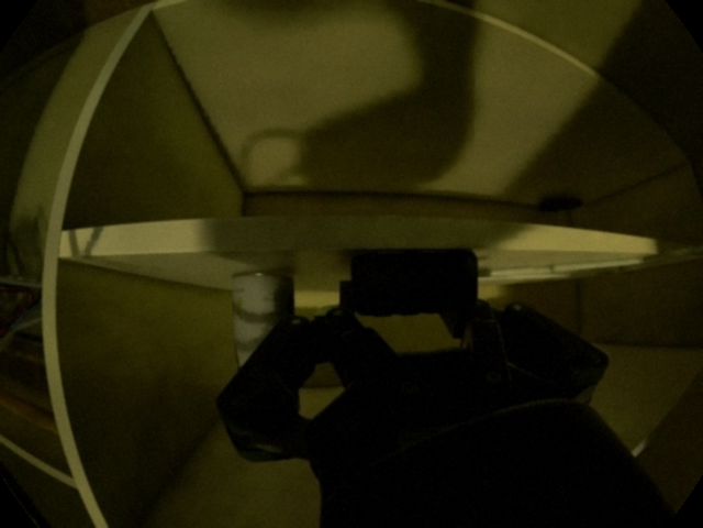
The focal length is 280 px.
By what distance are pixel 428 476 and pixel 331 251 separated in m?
0.08

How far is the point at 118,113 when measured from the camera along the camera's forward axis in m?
0.12

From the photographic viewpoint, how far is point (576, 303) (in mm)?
572

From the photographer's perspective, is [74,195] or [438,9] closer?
[74,195]

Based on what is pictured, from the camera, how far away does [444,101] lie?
257 mm

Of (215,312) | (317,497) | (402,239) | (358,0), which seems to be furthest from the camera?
(215,312)

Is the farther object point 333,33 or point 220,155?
point 220,155

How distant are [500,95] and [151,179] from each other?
0.34m

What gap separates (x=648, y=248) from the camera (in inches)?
5.43

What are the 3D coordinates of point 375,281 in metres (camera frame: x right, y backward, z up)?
(0.009, -0.108, -0.007)

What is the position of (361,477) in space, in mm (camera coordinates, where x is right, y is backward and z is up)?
(2, -39, -37)

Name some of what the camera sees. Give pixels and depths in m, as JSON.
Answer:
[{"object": "black remote", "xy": [376, 273], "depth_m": 0.108}]

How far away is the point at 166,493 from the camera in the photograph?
0.13 meters

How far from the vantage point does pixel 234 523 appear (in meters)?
0.12

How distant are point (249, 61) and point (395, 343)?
472mm

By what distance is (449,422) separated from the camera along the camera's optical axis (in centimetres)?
6.4

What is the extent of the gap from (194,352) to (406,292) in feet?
0.83

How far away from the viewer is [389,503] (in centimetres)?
3.1
